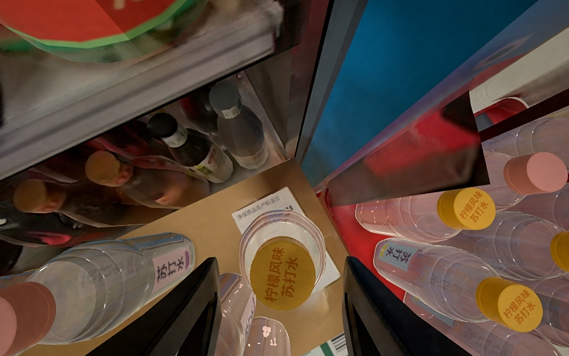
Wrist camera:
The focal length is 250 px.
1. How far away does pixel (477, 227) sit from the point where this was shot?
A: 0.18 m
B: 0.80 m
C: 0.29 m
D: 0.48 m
A
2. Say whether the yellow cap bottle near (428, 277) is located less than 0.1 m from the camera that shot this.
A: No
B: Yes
A
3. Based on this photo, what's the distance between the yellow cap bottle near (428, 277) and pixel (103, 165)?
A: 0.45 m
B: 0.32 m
B
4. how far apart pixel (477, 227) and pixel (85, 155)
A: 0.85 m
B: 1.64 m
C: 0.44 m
C
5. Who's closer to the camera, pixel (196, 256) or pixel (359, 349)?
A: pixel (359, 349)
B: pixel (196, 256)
A
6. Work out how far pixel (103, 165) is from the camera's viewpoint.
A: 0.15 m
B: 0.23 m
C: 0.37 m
B
